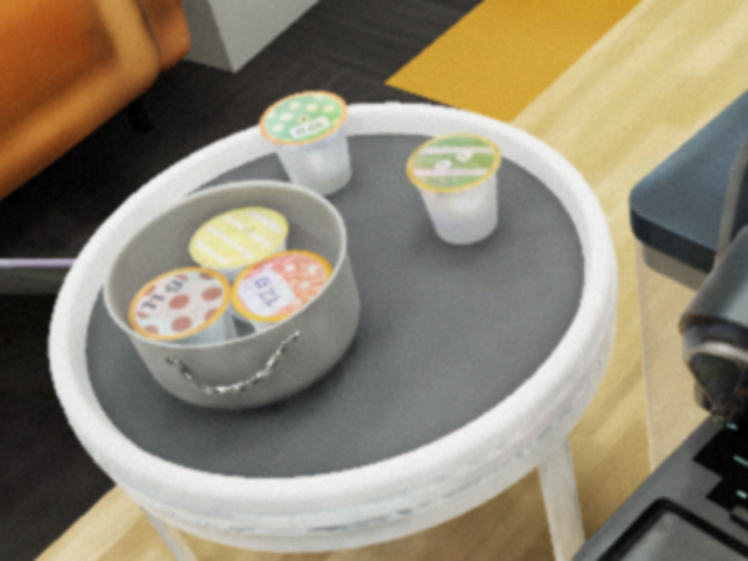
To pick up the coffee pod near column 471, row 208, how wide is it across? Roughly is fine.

Just about 0.04 metres.

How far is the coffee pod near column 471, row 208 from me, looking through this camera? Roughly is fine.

Around 0.63 metres.

